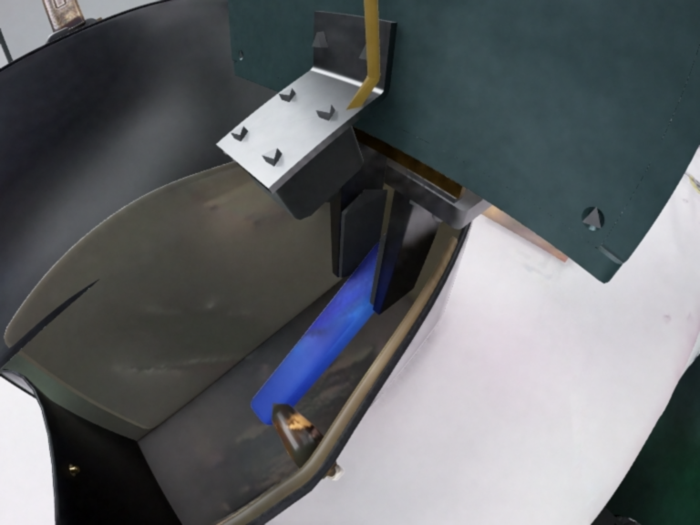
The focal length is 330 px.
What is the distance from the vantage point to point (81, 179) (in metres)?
0.125

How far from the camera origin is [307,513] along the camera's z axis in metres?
0.170

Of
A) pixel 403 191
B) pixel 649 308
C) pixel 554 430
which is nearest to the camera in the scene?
pixel 403 191

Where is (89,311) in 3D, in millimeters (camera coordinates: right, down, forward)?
(-119, 22, 120)

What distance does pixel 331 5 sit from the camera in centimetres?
6.8

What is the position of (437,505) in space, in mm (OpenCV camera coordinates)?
(55, 154, 169)

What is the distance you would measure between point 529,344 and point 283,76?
0.807ft

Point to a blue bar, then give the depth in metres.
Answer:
(328, 346), 0.155 metres

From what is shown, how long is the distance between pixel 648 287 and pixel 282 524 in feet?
1.288

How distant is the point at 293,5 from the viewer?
77 mm

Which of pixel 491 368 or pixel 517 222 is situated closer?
pixel 491 368

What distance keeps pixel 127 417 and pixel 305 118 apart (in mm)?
214

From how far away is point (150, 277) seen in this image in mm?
136

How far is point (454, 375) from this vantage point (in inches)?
8.80

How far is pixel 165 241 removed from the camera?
0.429 ft

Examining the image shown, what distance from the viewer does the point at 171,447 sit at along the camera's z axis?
188 millimetres

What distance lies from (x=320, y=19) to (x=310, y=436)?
12.2cm

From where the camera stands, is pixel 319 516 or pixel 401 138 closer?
pixel 401 138
